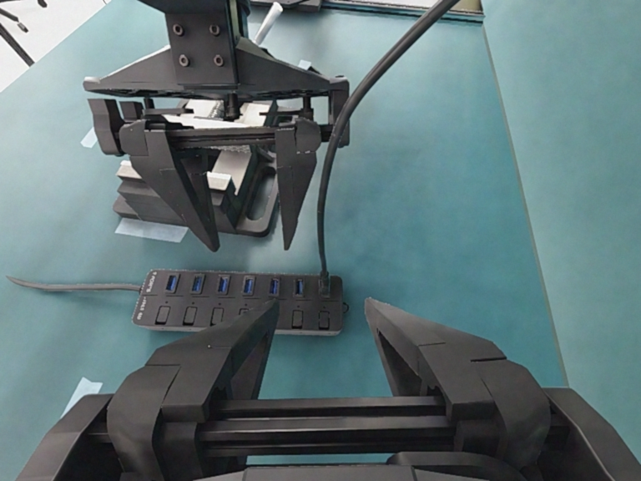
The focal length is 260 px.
The spot at pixel x=567, y=14 vs the spot at pixel x=318, y=316: is the first one farther from the camera?
[A] Yes
[B] No

[A]

Is the gap between the camera and the dark grey usb cable at x=428, y=21 smaller than 3.8 cm?
[A] No
[B] Yes

[A]

The spot at pixel x=327, y=211 vs the spot at pixel x=273, y=360: how much deeper into the scene is the first?
[A] 7 cm
[B] 4 cm

[A]

Measure the spot at pixel x=318, y=316 to the dark grey usb cable at x=428, y=21, straight line.
[A] 4 cm
[B] 18 cm
[C] 9 cm
[D] 2 cm

[B]

